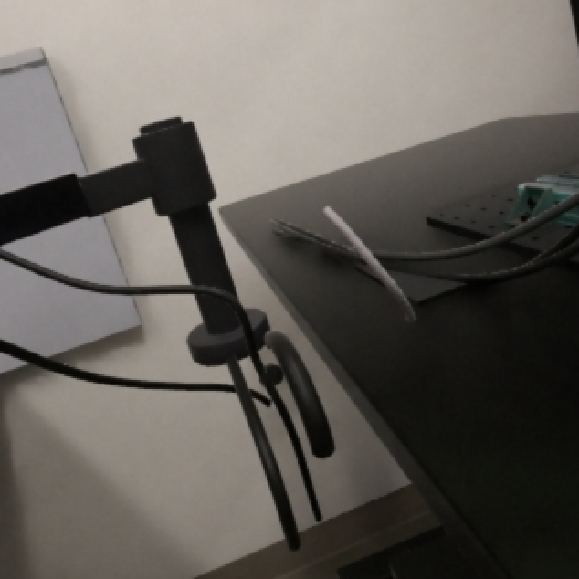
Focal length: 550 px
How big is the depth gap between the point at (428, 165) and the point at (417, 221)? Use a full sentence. The front-to-back separation from the point at (417, 221) back to the point at (428, 165) is 27.6 cm.
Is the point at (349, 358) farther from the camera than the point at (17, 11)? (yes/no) no
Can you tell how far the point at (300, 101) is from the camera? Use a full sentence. Looking through the camera, the point at (300, 101) is about 112.3 cm away.
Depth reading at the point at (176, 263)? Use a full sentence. Relative to the camera, the point at (176, 263) sits at a depth of 114.6 cm.
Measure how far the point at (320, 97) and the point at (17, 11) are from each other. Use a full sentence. The point at (320, 97) and the point at (17, 11) are 61.1 cm apart.
